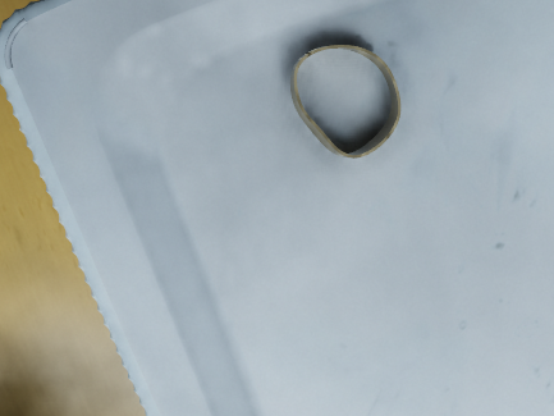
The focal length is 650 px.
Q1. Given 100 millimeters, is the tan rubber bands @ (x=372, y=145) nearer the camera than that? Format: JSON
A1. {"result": false}

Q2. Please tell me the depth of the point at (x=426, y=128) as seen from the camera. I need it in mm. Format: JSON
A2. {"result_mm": 249}

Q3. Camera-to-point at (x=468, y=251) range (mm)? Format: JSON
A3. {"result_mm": 262}

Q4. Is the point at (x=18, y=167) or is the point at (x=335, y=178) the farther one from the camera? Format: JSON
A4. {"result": "point at (x=18, y=167)"}

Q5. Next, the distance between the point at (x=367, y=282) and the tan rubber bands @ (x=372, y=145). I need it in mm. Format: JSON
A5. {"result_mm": 55}

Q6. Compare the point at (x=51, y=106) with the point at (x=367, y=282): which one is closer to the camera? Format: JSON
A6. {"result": "point at (x=51, y=106)"}

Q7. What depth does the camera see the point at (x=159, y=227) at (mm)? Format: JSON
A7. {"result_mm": 234}

